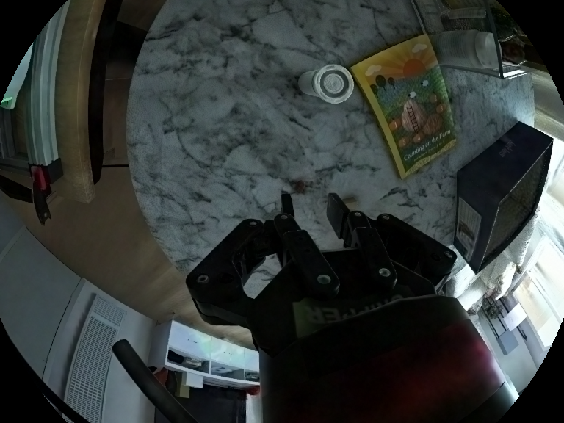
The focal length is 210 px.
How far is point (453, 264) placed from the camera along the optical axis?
0.078 metres

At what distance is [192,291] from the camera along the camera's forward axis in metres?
0.073

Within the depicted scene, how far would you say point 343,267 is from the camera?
86 millimetres

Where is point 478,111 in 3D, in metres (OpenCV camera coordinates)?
(0.370, -0.189, 0.231)

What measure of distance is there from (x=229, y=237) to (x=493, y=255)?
647mm

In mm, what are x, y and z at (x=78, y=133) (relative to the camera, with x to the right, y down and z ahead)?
(-346, -133, 213)

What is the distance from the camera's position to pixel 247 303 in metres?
0.076

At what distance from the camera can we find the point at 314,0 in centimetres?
14.8

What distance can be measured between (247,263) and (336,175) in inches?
8.34

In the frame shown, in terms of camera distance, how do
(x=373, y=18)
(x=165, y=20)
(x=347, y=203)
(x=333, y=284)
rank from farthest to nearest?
(x=347, y=203), (x=373, y=18), (x=165, y=20), (x=333, y=284)

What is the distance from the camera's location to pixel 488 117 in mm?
237

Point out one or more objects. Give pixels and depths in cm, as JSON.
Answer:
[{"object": "dark blue open box", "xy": [489, 181], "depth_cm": 23.8}]

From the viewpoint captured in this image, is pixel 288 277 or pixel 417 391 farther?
pixel 288 277

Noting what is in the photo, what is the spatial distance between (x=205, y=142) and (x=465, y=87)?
0.427m

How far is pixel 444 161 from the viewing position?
0.290 meters

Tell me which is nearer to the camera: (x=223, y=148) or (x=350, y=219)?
(x=350, y=219)

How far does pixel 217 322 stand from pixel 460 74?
44.0 centimetres

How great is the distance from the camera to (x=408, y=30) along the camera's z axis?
6.52 inches
